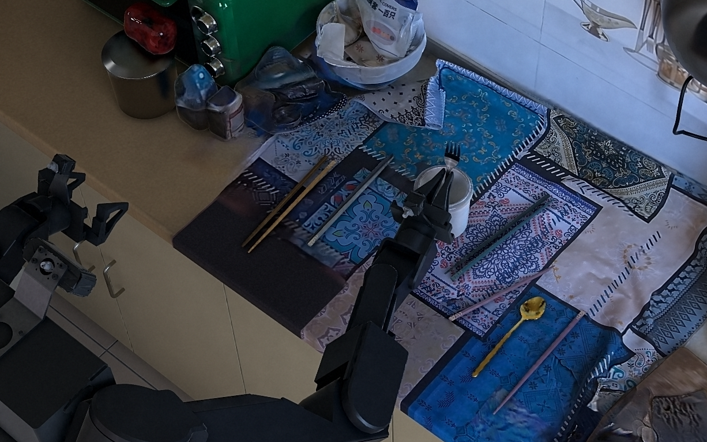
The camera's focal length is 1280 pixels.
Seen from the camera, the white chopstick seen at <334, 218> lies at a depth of 2.17 meters.
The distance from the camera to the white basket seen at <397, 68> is 2.25 meters.
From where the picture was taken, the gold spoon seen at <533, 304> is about 2.05 meters away.
